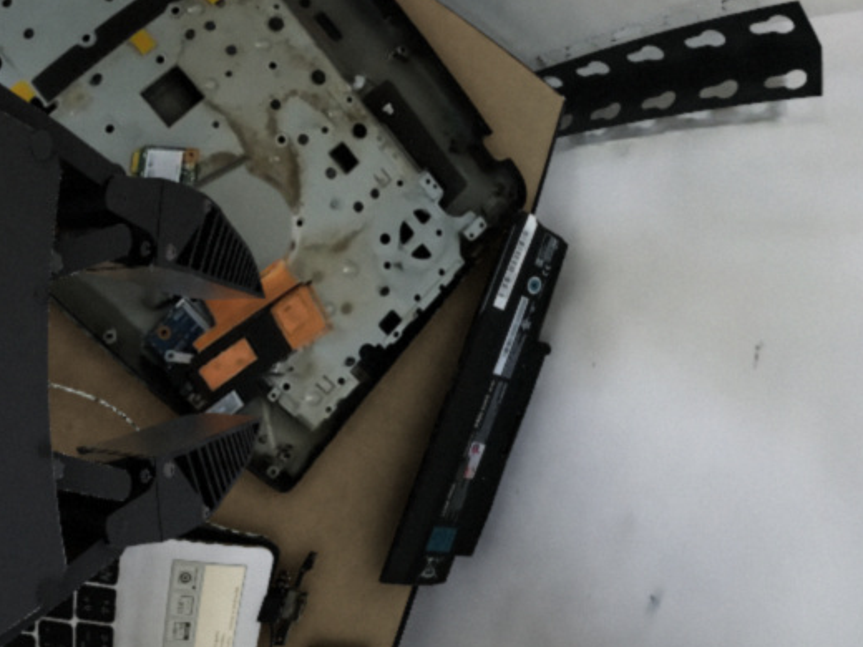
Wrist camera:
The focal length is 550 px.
Q: lateral offset of the black laptop battery from the end effector's fingertips. Tell me briefly.
Looks like 8.0 centimeters to the right.
whats the distance gripper tips -> the heatsink plate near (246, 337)
Tell me briefly.
About 3.9 centimeters from the heatsink plate.
The black laptop battery is how far from the camera? Tell me briefly.
Depth: 28.7 centimeters.
up/down in my cam frame to face the small blue circuit board near (188, 330)
Tell me briefly.
Up, in the camera frame.
Checking: how far is the surface at (218, 588) from my camera right now? Tell me briefly.
That's 21.7 centimeters.
